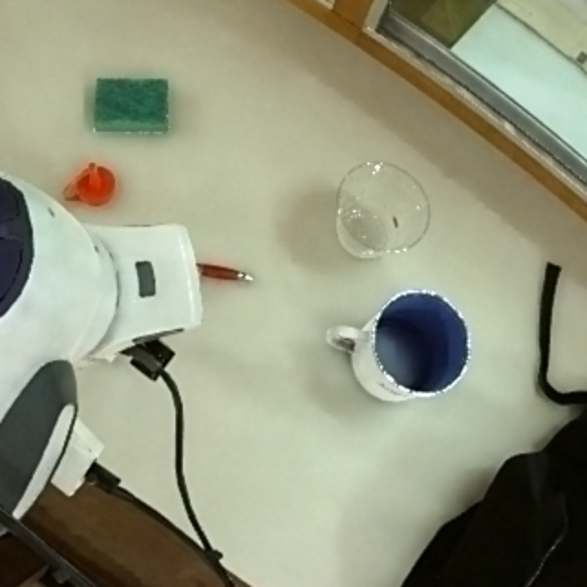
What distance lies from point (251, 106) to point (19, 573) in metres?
0.742

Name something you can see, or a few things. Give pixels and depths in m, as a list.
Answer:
- green sponge [134,106]: 0.663 m
- clear container [392,205]: 0.679 m

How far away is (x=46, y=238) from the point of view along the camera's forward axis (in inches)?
9.20

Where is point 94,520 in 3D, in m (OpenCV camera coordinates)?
(-0.413, 0.475, 1.249)

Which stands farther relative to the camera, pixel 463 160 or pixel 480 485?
pixel 463 160

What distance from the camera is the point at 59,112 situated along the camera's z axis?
2.190 ft

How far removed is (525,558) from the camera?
558 millimetres

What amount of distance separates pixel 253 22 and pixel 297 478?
0.534 meters

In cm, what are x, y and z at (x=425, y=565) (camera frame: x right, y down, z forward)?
(13.5, 27.2, 60.2)

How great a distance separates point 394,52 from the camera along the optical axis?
0.647m

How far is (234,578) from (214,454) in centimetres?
80.7

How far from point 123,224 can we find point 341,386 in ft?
0.908

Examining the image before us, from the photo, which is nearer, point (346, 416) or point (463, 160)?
point (346, 416)

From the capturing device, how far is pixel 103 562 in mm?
1227

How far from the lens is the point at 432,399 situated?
0.657m

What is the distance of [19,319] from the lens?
0.731 feet

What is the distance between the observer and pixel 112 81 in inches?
26.31
